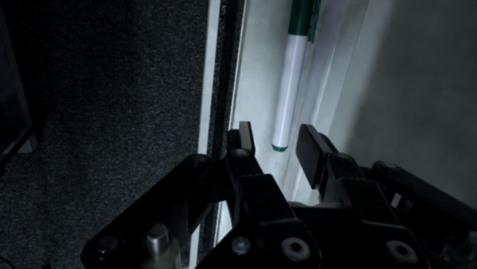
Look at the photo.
**Question:** How far the fingers are from the marker located at (295, 54)? Tell me briefly.
**Answer:** Close to 9.1 centimeters.

**Question:** Calculate the gripper-frame translation, excluding approach, that aligns the gripper with the spot at (272, 43). Reply in plain English.
**Answer:** Needs 1.1 centimeters to the right and 4.7 centimeters up to point at the spot at (272, 43).

**Question:** To center the gripper on the spot at (388, 138), go left or right? Tell me briefly.
**Answer:** Hmm, right.

**Question:** up/down in my cam frame to face the spot at (388, 138)
Tell me briefly.
**Answer:** Down.

